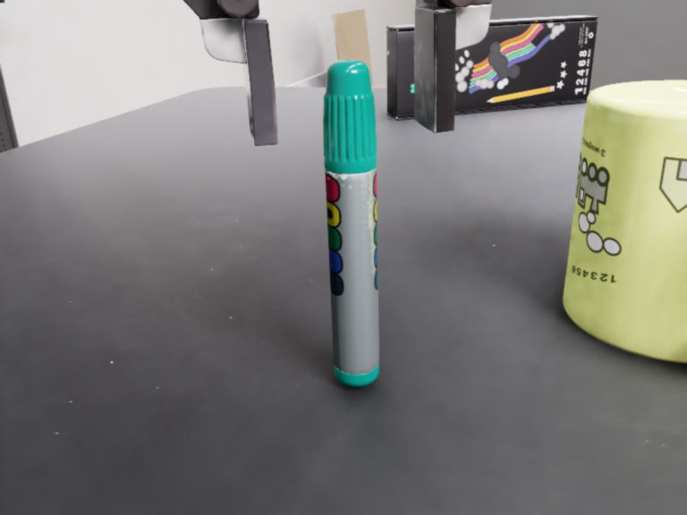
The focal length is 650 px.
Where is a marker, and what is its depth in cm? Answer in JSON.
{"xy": [359, 308], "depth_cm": 22.7}
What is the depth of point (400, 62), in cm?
68.4
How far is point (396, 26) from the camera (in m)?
0.687
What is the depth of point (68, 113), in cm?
126.1
